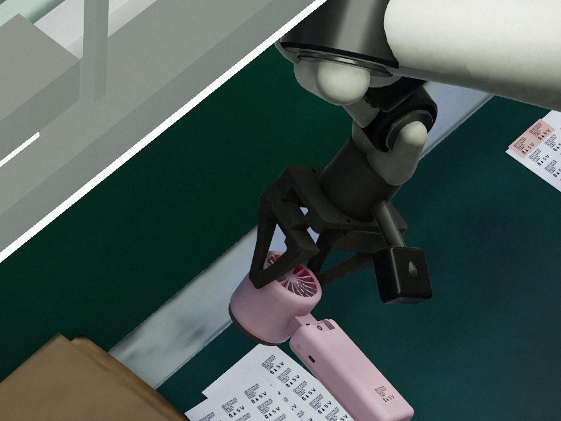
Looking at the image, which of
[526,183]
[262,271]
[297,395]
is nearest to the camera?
[262,271]

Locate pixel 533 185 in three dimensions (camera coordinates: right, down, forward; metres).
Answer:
(0.234, -0.023, 2.333)

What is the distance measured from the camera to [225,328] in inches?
86.95

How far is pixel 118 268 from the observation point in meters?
2.251

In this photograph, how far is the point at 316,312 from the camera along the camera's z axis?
7.315 feet

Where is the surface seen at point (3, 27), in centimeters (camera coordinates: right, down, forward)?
(-12.8, -8.5, 116.6)

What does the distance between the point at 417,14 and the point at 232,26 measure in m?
0.364

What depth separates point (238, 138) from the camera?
7.710ft

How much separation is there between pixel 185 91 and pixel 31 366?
37.11 inches

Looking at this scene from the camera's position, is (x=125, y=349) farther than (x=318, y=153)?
No

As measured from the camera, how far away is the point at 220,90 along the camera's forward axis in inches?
93.82

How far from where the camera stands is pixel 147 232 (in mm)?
2277

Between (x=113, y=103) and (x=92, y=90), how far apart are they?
1.3cm

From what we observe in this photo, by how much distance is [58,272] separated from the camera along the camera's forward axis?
224.3 centimetres

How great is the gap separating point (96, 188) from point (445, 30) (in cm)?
78.1

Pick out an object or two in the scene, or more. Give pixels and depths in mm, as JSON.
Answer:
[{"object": "pink fan", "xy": [373, 406], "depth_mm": 2005}, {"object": "small label", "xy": [525, 143], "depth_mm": 2358}]

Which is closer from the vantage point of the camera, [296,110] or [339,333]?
[339,333]

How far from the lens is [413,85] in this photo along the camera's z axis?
74.49 inches
